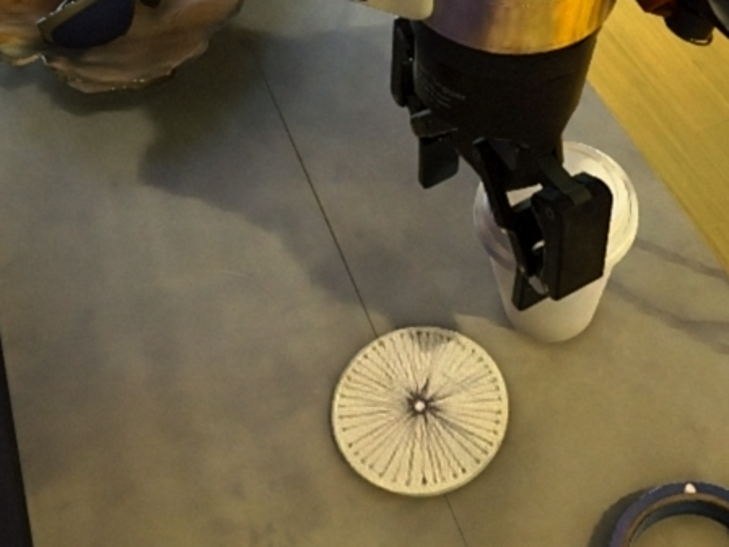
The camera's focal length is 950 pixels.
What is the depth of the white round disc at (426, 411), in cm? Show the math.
Actual size ~ 10.3 cm
Edges: (332, 411), (507, 411)
Size in the image = 507 - 332 = 175 px
Depth = focal length * actual size / size in the image = 950 * 10.3 / 175 = 55.9 cm
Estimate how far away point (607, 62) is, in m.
1.750
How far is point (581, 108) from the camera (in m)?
0.703
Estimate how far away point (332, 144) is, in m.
0.695
